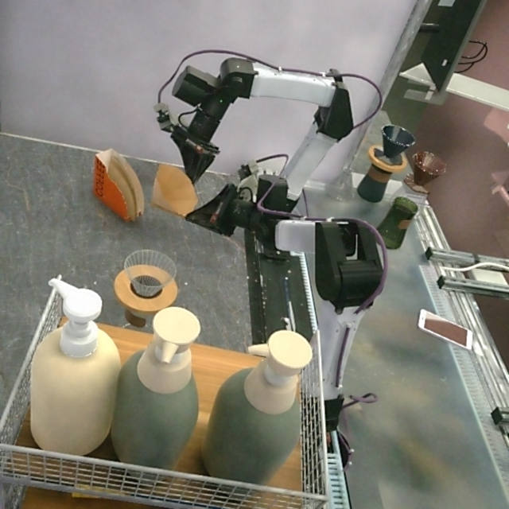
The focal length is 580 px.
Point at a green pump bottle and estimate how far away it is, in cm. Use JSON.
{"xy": [154, 425], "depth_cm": 48.7}
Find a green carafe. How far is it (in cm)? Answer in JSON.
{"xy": [392, 237], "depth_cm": 161.1}
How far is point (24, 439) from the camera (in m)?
0.56
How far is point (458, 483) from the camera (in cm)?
113.9
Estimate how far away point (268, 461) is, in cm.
51.0
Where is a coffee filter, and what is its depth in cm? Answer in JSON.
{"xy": [177, 188], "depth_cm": 129.5}
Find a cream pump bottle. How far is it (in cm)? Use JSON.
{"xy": [87, 376], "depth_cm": 49.1}
